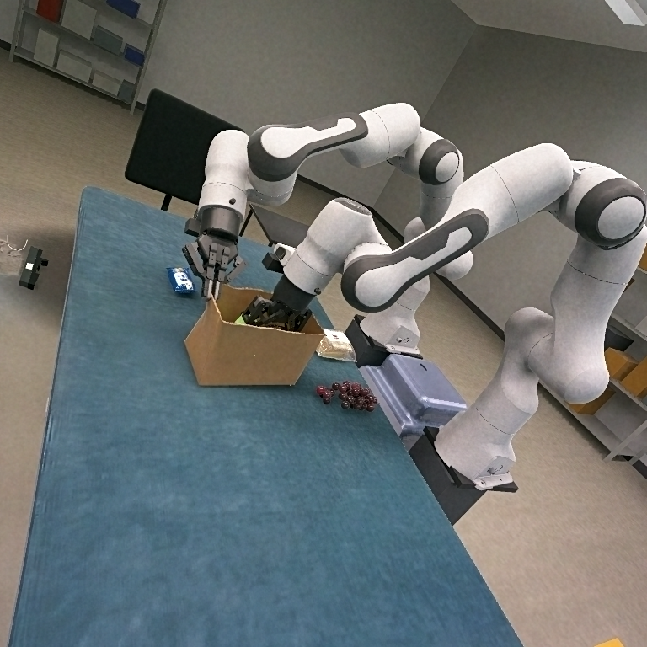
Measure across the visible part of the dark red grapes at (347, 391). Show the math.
Real size ~ 6.4 cm
Opposite edges: (346, 409), (349, 381)
Size in pixels = sqrt((349 - 346)**2 + (409 - 381)**2) = 28 px
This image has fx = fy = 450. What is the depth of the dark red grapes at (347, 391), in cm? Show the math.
Distance from the camera = focal length * real size / size in pixels = 450 * 6.4 / 28 = 102.9 cm
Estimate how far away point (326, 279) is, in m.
0.831
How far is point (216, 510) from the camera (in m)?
0.652
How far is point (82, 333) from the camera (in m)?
0.816
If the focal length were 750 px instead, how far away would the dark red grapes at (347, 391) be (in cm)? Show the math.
Distance from the camera = focal length * real size / size in pixels = 750 * 6.4 / 28 = 171.4 cm
